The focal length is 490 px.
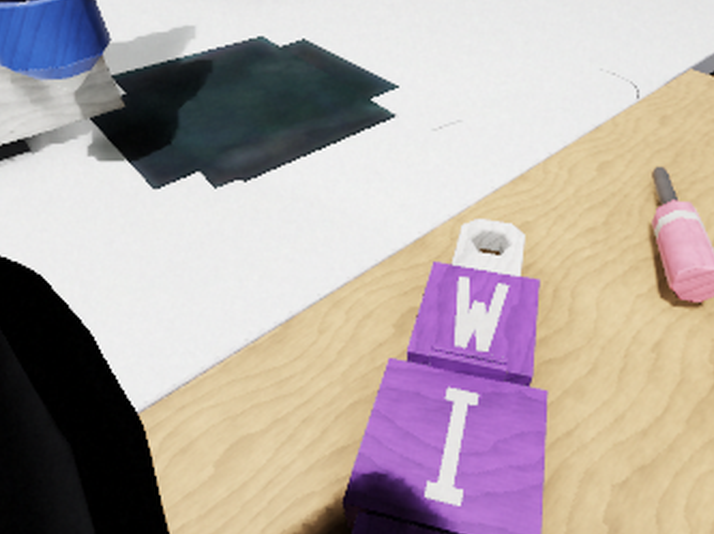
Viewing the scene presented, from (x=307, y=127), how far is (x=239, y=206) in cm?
6.8

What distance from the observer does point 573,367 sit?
14.1 centimetres

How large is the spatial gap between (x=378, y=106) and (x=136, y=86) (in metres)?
0.145

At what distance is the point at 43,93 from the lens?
0.795 ft

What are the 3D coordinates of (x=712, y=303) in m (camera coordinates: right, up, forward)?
(0.124, -0.012, 0.151)

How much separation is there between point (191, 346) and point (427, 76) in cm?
21.5

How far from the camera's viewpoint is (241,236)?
7.79 inches

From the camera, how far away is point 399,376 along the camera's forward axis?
0.417ft

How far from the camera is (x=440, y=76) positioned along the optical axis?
290 mm

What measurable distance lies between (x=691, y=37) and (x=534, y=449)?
35.1 centimetres

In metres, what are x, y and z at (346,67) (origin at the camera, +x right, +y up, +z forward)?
(0.000, 0.127, 0.306)

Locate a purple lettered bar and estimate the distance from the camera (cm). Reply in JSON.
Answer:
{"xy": [436, 515], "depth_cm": 10.3}

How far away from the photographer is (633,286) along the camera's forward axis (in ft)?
0.526

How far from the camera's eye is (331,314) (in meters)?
0.165

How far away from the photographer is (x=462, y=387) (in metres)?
0.123
